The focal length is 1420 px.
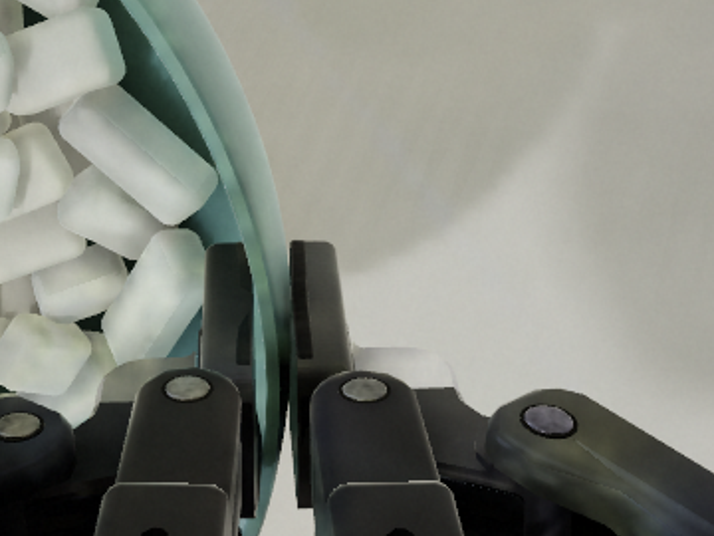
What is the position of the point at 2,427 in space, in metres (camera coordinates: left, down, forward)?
(0.038, 0.017, 0.149)

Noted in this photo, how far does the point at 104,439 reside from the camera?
158 millimetres

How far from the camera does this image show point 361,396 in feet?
0.513

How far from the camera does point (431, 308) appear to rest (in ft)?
1.062

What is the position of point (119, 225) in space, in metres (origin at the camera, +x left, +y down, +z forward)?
(0.039, -0.007, 0.232)

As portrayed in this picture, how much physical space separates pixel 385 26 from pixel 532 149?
41 mm

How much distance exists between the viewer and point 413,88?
30.1 centimetres

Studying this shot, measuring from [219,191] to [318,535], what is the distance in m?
0.090

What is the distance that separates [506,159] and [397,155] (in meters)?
0.023

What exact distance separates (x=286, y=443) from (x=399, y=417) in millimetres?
196

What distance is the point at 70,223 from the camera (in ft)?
0.757

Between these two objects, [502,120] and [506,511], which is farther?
[502,120]

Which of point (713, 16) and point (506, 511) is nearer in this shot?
point (506, 511)

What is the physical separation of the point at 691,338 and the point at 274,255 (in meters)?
0.162

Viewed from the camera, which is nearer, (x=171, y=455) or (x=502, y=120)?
(x=171, y=455)

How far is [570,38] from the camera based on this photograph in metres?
0.292

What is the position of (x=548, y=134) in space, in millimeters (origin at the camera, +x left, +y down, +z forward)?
(-40, -28, 301)

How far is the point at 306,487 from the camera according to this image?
0.175 meters

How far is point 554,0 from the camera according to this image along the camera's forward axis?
289 millimetres

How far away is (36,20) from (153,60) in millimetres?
23

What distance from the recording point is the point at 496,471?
15.3cm
